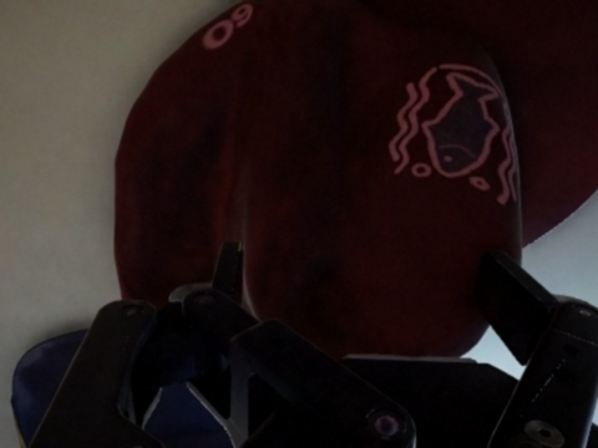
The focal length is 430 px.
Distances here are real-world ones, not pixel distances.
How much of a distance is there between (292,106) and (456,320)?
106 mm

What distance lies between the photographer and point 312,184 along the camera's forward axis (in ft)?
0.556

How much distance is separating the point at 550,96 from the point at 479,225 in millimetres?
96

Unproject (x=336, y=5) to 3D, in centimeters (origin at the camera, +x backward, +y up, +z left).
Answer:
(-19.4, 9.7, -1.7)

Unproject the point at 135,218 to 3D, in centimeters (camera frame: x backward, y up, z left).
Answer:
(-20.9, 0.3, 8.1)

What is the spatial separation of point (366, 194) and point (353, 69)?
5.8 centimetres

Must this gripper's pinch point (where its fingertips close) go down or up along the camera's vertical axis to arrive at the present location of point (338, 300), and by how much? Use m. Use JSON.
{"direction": "down", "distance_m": 0.019}

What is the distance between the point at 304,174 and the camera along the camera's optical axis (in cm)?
17.2

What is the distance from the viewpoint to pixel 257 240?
6.94 inches

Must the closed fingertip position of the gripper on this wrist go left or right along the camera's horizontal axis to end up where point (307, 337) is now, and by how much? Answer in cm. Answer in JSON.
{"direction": "left", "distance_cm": 1.9}

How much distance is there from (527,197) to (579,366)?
0.532 feet

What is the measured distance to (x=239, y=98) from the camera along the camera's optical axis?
192mm

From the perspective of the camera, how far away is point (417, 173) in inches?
6.84

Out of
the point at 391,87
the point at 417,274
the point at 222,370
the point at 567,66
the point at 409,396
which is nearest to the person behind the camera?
the point at 409,396

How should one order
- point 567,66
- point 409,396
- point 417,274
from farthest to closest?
point 567,66 > point 417,274 > point 409,396

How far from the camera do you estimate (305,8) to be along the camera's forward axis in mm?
183

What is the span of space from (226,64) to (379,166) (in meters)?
0.080

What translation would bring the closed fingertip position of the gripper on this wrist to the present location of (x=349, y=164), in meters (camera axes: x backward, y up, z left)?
(-0.007, 0.037, 0.001)

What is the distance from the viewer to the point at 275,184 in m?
0.175

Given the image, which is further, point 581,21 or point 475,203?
point 581,21

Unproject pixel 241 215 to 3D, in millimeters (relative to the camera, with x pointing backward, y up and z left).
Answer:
(-194, 4, 26)

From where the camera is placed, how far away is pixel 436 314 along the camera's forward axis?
168mm

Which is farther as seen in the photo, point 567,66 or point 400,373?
point 567,66

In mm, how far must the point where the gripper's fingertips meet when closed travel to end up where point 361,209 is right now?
18

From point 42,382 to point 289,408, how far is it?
24.3 centimetres

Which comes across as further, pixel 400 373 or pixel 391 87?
pixel 391 87

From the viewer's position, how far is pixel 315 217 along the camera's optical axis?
169 mm
